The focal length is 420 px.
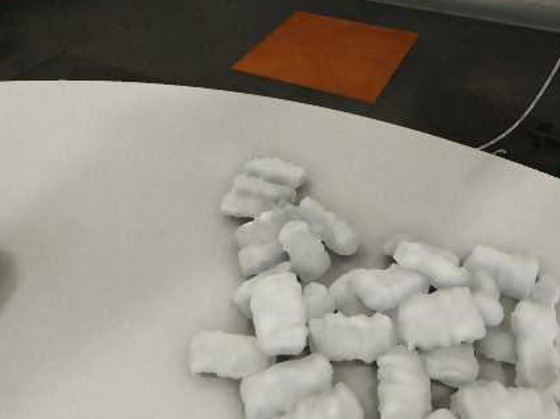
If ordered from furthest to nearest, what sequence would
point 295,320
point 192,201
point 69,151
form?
point 69,151
point 192,201
point 295,320

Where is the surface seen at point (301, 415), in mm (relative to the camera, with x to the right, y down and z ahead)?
(6, 56, 113)

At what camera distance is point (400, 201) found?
0.577ft

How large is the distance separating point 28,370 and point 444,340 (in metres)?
0.13

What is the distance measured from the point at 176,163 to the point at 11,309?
0.09 meters

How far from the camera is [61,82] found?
26.2 cm

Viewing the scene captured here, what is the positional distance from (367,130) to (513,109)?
4.928 feet

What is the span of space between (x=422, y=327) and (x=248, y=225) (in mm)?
72

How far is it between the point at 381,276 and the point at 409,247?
0.050ft

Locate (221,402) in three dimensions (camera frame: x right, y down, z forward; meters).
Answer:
(-0.017, 0.058, 0.126)

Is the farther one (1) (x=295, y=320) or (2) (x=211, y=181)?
(2) (x=211, y=181)

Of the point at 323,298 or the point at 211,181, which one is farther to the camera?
the point at 211,181

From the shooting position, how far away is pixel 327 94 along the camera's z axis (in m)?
1.58

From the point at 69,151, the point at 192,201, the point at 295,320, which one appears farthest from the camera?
the point at 69,151

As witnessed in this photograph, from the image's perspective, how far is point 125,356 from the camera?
13.9 centimetres

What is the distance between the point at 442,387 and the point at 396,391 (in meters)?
0.02

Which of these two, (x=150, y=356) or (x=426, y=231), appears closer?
(x=150, y=356)

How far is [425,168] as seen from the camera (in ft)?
0.62

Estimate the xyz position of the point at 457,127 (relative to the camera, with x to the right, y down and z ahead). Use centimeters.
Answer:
(60.8, -28.1, 139.7)

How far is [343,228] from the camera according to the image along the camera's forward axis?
0.15 metres

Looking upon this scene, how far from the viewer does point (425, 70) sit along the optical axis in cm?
165.9

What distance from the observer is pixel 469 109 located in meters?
1.46

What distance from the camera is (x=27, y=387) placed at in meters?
0.14
